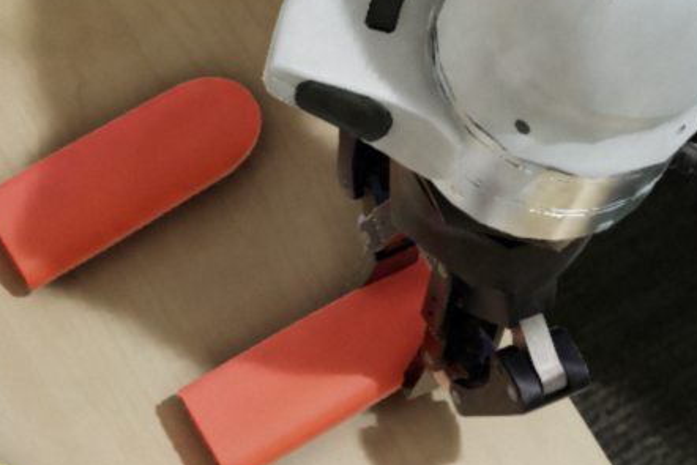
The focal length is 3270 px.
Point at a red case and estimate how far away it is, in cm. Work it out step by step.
Location: (309, 393)
Edges: (297, 321), (352, 417)
Size in the image = √((352 - 297)² + (417 - 321)²) = 111 px
True size ≈ 4.0 cm
Distance from the camera = focal length × true size / size in the image = 3270 × 4.0 / 111 = 117.8 cm
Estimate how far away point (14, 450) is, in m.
1.207
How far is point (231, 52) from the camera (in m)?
1.246
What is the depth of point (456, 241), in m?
1.057
